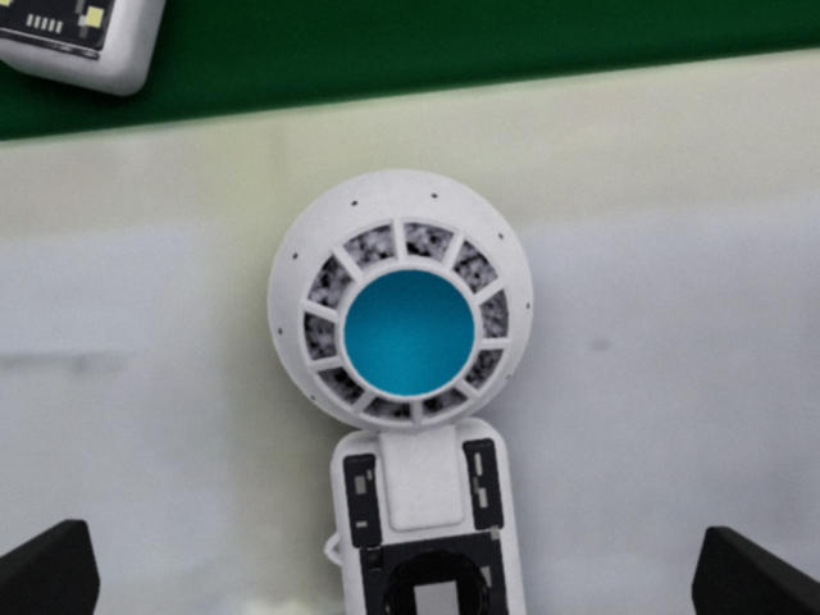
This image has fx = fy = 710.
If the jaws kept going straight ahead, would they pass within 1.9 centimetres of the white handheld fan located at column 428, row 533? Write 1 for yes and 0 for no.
0

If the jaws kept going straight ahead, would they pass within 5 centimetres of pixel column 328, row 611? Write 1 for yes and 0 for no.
0

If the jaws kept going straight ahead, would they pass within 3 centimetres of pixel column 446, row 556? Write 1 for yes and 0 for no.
0

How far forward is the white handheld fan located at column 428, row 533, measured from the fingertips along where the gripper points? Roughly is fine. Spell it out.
Five centimetres.

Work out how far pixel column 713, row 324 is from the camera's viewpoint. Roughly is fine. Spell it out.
Twenty-one centimetres.

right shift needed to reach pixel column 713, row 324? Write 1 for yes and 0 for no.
1

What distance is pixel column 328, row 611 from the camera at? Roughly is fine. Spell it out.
Twenty centimetres.

